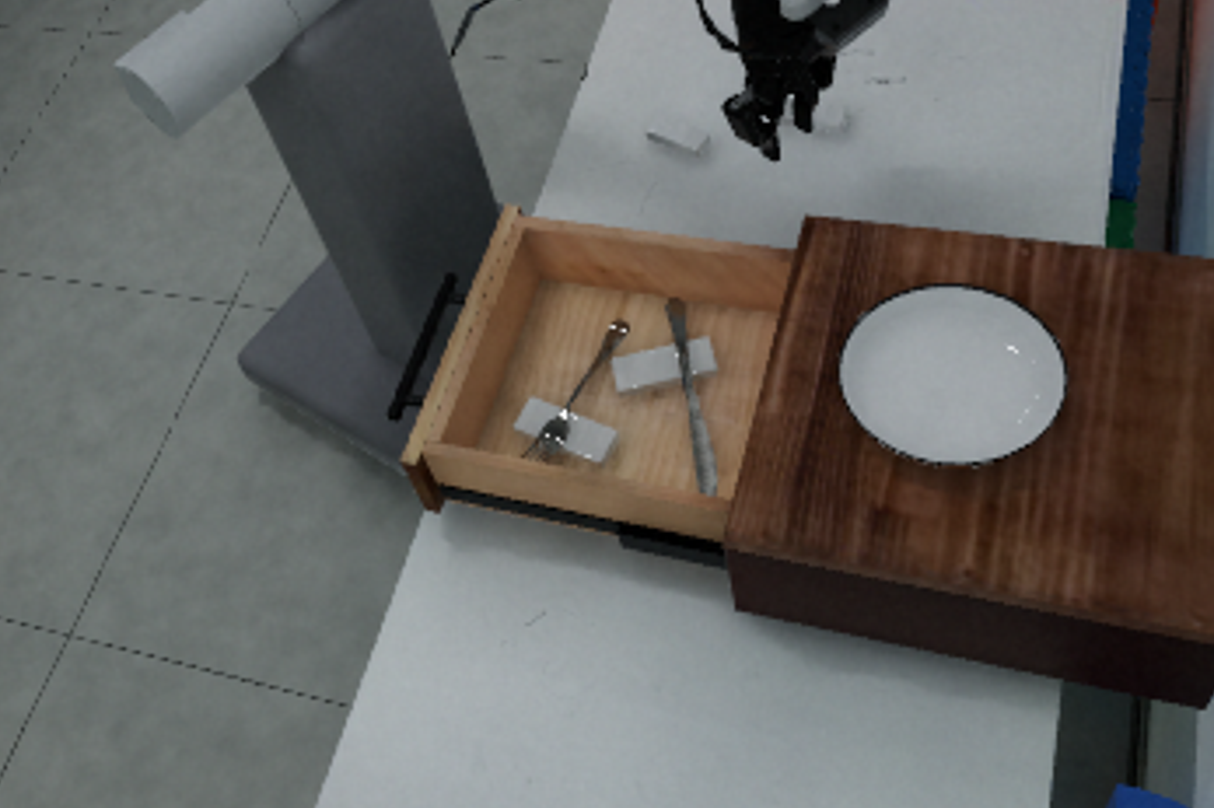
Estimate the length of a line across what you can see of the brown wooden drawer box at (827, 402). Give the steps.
Real size ≈ 36.9 cm
Opposite edges: (804, 625), (847, 220)
Size in pixels = √((847 − 804)² + (625 − 220)²) = 407 px
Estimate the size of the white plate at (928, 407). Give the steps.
Real size ≈ 17.9 cm
Opposite edges: (837, 376), (1067, 376)
Size in pixels = 1067 − 837 = 230 px
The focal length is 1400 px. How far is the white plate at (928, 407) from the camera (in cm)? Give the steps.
Depth = focal length × real size / size in pixels = 1400 × 17.9 / 230 = 109.0 cm
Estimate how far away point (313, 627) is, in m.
1.91
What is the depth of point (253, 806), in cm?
178.4
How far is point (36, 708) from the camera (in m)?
1.94
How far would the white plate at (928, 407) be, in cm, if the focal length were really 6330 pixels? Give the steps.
Depth = focal length × real size / size in pixels = 6330 × 17.9 / 230 = 492.6 cm
